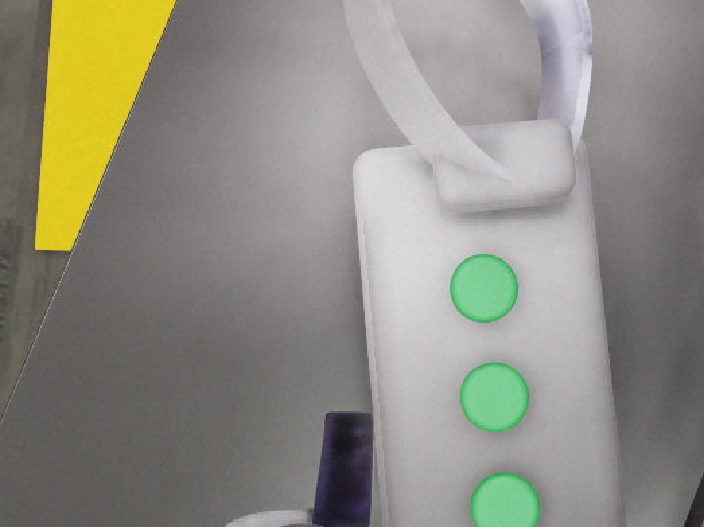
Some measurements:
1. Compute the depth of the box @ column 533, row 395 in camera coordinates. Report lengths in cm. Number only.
21.3
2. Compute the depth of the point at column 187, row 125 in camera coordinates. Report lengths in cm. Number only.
25.8
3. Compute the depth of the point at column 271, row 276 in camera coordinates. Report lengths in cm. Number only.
25.4
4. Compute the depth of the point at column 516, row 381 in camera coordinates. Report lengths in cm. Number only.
21.0
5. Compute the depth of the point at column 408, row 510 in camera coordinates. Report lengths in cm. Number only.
21.2
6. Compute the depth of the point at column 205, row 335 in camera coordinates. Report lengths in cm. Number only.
25.3
